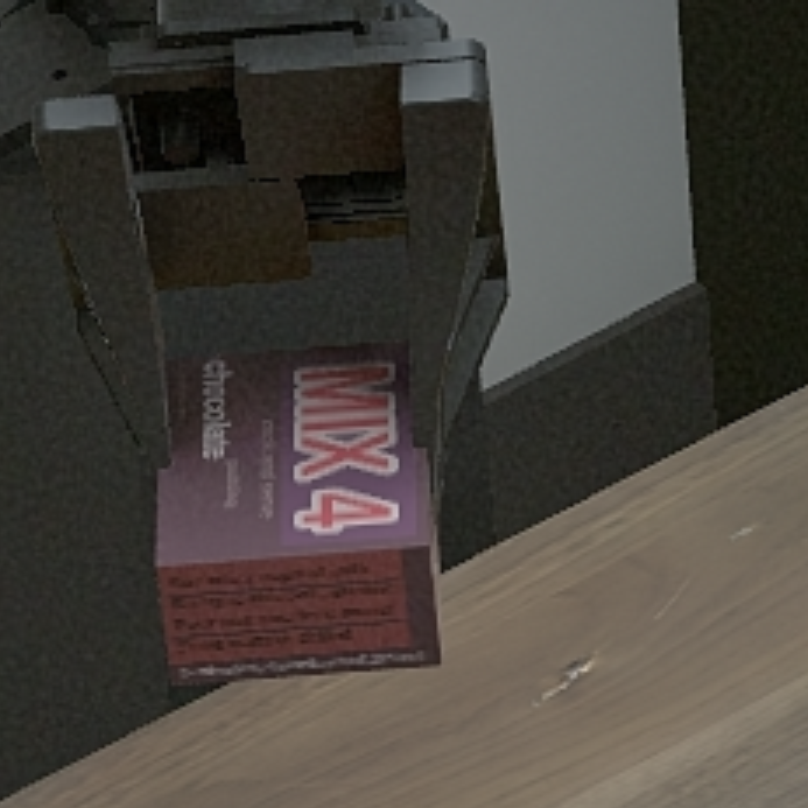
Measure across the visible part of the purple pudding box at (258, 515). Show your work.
Real size ≈ 6.6 cm
Endpoints: (157, 523), (429, 502)
Size in the image = √((429 − 157)² + (523 − 502)²) = 273 px
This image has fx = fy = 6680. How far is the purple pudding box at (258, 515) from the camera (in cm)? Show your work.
Depth = focal length × real size ÷ size in the image = 6680 × 6.6 ÷ 273 = 161.5 cm
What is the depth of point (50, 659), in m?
2.37
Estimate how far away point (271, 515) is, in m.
1.63
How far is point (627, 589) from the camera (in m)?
1.97
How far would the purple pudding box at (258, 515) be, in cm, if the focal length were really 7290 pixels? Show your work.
Depth = focal length × real size ÷ size in the image = 7290 × 6.6 ÷ 273 = 176.2 cm
